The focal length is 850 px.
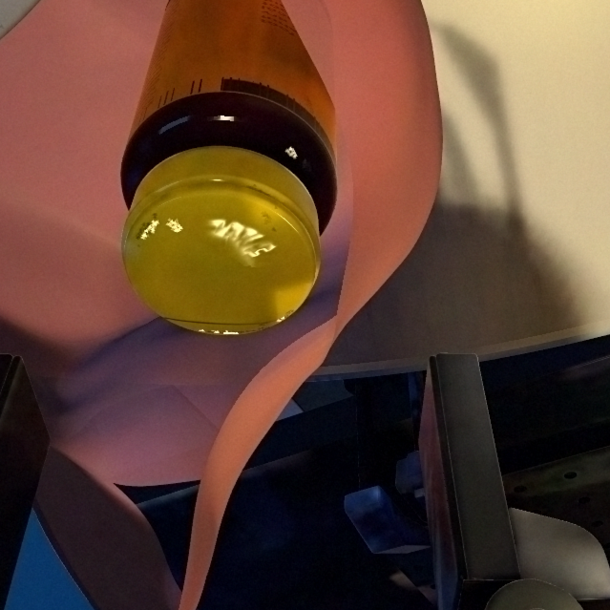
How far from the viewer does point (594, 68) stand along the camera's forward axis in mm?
262

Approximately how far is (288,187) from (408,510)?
11.32 inches

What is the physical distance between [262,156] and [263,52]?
0.03 meters

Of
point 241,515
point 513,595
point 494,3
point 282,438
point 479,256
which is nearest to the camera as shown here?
point 513,595

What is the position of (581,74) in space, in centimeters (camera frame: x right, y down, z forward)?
(8.6, -7.1, 26.4)

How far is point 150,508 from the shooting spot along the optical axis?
46.0cm

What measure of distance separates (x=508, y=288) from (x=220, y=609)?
326mm

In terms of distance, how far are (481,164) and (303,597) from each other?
341 mm

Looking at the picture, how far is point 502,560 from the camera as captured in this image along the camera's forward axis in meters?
0.10

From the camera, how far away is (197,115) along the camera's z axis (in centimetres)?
17.7

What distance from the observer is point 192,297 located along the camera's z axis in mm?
176

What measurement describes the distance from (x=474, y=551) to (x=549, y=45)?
197 millimetres

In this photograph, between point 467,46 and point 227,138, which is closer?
point 227,138

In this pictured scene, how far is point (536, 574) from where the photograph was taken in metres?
0.10

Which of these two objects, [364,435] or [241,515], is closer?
[364,435]

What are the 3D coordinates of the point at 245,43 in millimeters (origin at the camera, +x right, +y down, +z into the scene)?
(-13, -59, 194)

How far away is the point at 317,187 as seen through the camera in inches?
7.38

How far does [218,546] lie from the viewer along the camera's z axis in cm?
48.9

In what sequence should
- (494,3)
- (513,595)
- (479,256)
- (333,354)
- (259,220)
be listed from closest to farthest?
(513,595), (259,220), (494,3), (479,256), (333,354)

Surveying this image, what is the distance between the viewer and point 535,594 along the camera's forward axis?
0.310 ft

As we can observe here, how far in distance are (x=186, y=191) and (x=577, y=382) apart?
10.64 inches

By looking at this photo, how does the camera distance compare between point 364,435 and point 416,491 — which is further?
point 364,435

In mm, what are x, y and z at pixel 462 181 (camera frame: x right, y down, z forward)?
(54, -42, 292)
